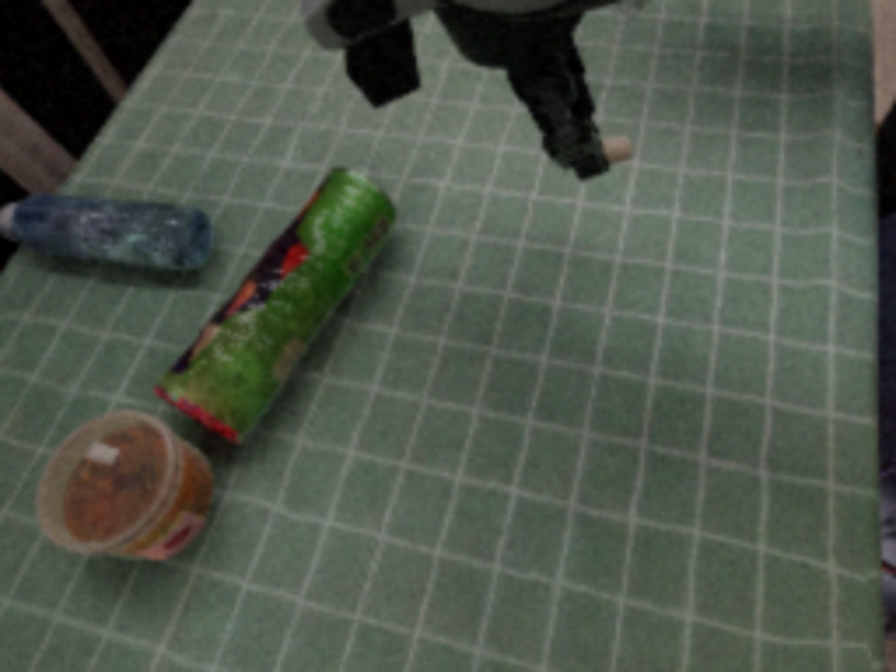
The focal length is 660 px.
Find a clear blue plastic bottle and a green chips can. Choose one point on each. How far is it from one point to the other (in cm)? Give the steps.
Clear blue plastic bottle: pixel (152, 229), depth: about 51.3 cm
Green chips can: pixel (330, 232), depth: about 48.2 cm
Difference in the image plane: about 14.6 cm
Depth difference = 51.3 - 48.2 = 3.1 cm
Straight-line distance = sqrt(difference in the image plane^2 + depth difference^2) = sqrt(14.6^2 + 3.1^2) = 14.9 cm
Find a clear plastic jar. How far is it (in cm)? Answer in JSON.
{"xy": [190, 519], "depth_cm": 42.2}
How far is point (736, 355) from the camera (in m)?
0.464
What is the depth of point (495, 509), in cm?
43.0
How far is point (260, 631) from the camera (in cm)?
40.7
